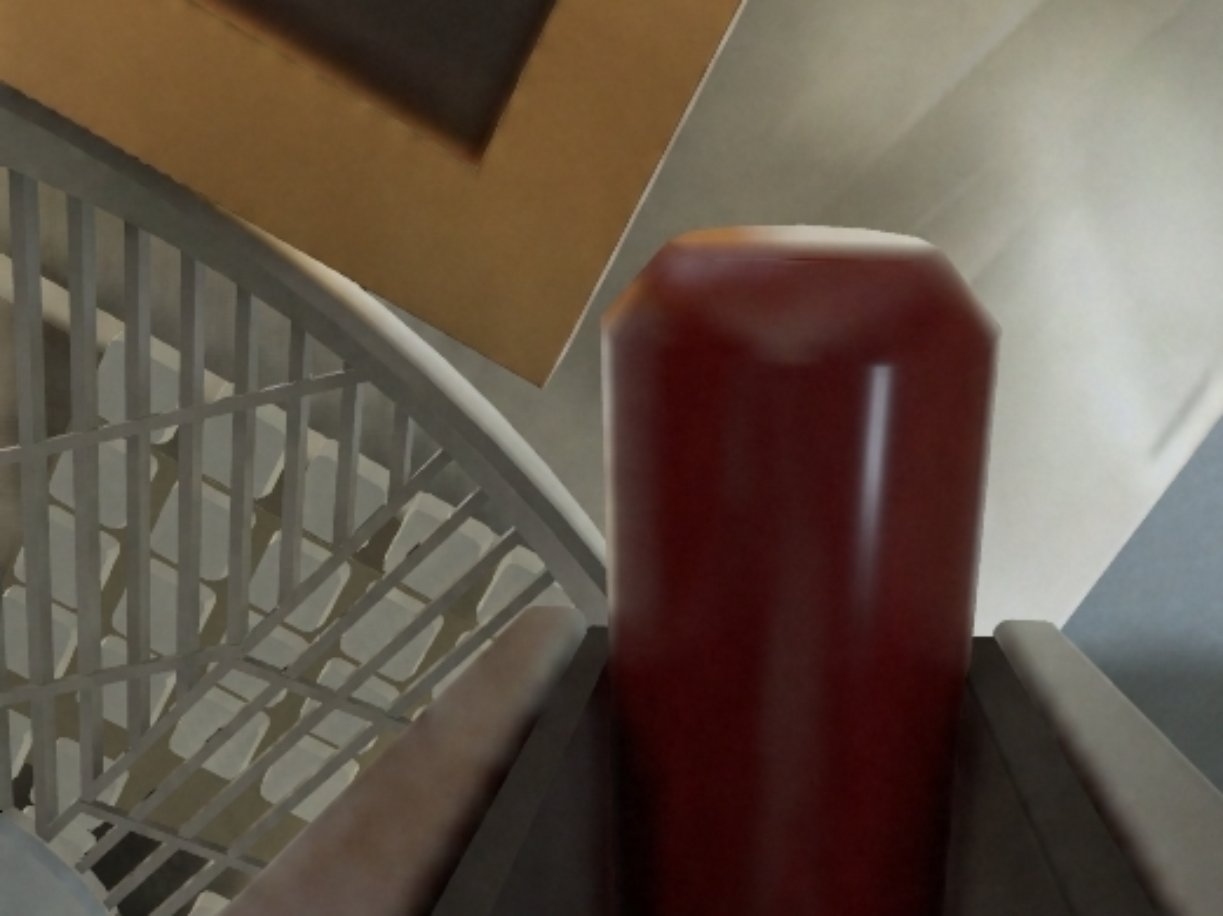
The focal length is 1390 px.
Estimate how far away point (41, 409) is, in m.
0.231
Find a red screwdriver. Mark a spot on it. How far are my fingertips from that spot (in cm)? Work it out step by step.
Where the fingertips would meet: at (782, 833), depth ≈ 9.2 cm
Red screwdriver: at (818, 593), depth ≈ 6.8 cm
Forward = object depth - fingertip depth = 6.8 - 9.2 = -2.4 cm
Right of the fingertips ≈ 0.1 cm
Down from the fingertips ≈ -1.5 cm
Distance = sqrt(forward^2 + right^2 + down^2) = sqrt((-2.4)^2 + 0.1^2 + (-1.5)^2) = 2.8 cm
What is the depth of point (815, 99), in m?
0.237
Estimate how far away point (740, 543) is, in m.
0.067
